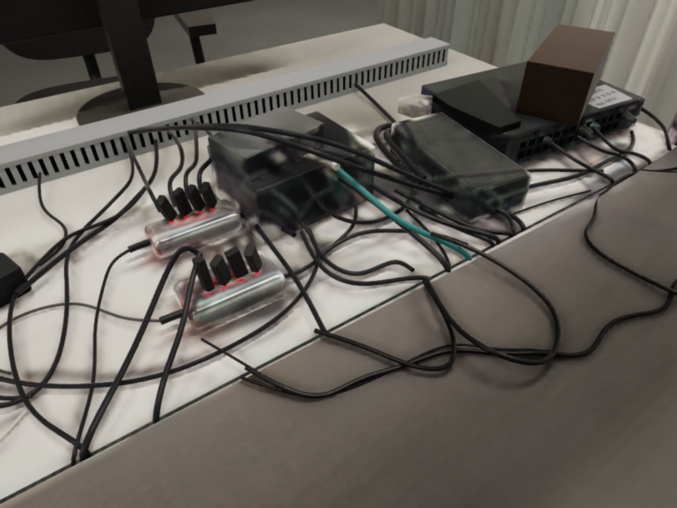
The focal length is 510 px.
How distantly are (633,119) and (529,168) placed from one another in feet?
0.605

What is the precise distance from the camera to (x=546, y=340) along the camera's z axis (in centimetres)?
43.3

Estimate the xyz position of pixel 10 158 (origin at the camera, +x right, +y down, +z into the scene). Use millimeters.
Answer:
(-398, -116, 614)

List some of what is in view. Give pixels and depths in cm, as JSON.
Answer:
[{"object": "black cable", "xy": [582, 353], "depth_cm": 41.7}, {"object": "brown box", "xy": [570, 72], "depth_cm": 62.8}, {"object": "black slab", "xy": [486, 105], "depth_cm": 68.9}]

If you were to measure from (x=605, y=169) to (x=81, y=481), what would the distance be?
669 mm

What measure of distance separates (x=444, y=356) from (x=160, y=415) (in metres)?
0.231

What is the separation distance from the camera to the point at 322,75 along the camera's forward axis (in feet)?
2.665

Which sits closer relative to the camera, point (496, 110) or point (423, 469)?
point (423, 469)

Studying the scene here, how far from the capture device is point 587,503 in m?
0.329

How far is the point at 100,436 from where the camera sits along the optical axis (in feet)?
1.236

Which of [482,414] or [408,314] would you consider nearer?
[482,414]

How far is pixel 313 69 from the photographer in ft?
2.731

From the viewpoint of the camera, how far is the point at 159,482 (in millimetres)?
341

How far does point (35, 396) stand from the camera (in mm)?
403

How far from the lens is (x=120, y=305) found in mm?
480

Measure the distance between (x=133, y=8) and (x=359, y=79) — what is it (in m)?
0.356

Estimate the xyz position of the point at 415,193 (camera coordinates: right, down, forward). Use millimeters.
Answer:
(95, -74, 623)

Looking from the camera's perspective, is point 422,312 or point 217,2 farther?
point 217,2
